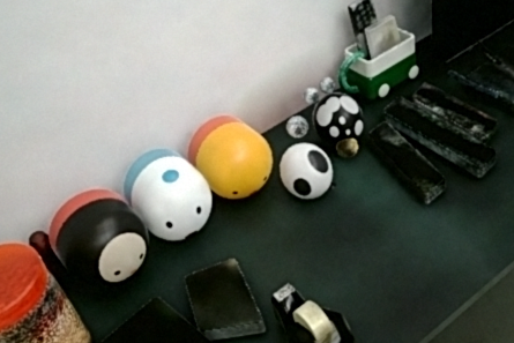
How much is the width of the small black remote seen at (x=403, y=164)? Somewhere near 4.4 centimetres.
